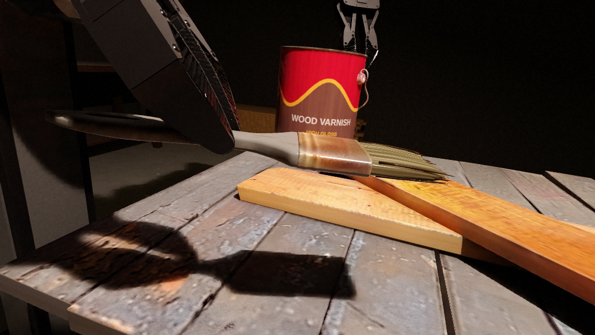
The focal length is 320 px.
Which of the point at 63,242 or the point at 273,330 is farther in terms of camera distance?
the point at 63,242

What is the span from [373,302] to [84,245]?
9.78 inches

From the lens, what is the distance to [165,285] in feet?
0.772

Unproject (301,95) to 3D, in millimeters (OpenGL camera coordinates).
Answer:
(8, 129, -569)

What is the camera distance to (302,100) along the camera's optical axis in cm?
57.0

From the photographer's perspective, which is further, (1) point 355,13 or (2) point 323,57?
(1) point 355,13

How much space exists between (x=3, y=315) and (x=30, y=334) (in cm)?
87.1

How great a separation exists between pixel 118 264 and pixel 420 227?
274 millimetres

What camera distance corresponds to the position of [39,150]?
21.02 inches

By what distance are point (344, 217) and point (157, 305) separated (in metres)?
0.197

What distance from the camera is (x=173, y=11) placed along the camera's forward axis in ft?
0.576

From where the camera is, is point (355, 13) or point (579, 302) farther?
point (355, 13)

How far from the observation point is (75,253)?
26.4 centimetres

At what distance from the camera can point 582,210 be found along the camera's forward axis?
46.1 cm

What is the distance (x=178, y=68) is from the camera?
0.447 ft

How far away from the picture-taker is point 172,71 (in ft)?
0.448

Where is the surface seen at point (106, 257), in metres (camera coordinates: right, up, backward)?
(-0.159, -0.075, -0.261)
